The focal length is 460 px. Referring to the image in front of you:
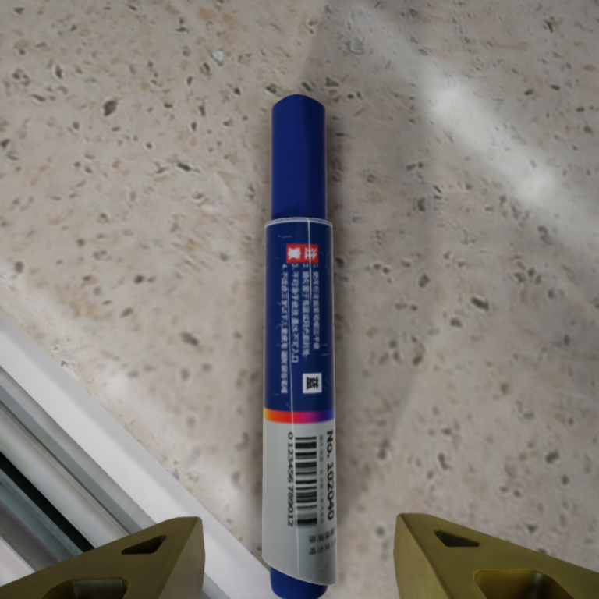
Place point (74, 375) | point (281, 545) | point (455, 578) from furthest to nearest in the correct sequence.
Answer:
1. point (74, 375)
2. point (281, 545)
3. point (455, 578)

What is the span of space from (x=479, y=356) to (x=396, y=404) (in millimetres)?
28

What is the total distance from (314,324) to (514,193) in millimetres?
75

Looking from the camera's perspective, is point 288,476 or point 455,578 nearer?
point 455,578

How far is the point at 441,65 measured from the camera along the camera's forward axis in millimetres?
140

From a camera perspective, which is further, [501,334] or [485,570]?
[501,334]

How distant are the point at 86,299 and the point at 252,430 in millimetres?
61

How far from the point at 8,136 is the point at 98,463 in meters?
0.104

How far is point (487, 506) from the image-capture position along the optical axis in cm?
13.3

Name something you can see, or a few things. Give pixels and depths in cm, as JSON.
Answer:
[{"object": "blue marker pen", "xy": [310, 544], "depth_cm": 11.2}]

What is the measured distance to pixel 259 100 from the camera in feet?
0.455

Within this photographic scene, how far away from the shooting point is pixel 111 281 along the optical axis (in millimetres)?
135

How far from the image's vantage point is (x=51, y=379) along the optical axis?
0.152m

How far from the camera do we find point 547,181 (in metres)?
0.139

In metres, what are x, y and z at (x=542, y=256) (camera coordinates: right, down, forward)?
(0.072, -0.013, 0.137)

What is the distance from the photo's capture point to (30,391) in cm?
15.1

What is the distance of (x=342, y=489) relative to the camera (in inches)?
5.22

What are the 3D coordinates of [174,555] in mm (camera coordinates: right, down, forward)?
(-19, 39, 71)
